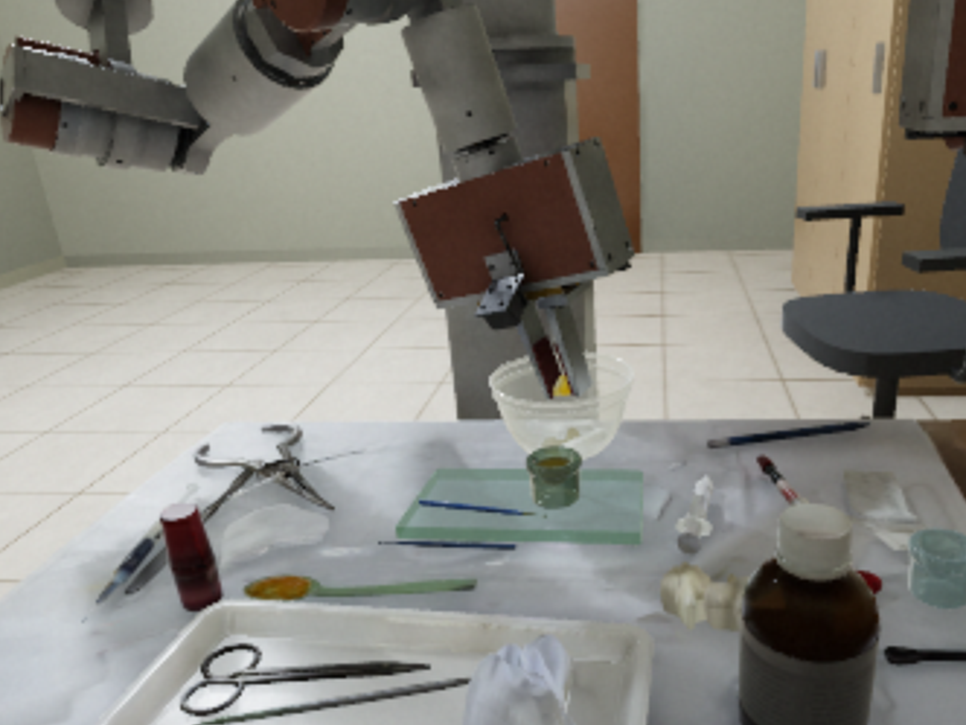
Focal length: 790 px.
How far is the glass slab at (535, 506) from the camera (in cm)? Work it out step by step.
Real size ≈ 15.4 cm
Edge pixels: (407, 506), (643, 506)
Apparent size = 643 − 407 = 236 px
Distance from the camera = focal length × real size / apparent size = 790 × 15.4 / 236 = 51.6 cm
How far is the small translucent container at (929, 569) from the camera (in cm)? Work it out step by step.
Real size ≈ 4.2 cm
Edge pixels: (945, 529), (945, 608)
Apparent size = 608 − 529 = 79 px
Distance from the camera = focal length × real size / apparent size = 790 × 4.2 / 79 = 42.0 cm
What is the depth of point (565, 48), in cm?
72.6
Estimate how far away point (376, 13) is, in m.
0.46
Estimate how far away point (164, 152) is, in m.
0.66
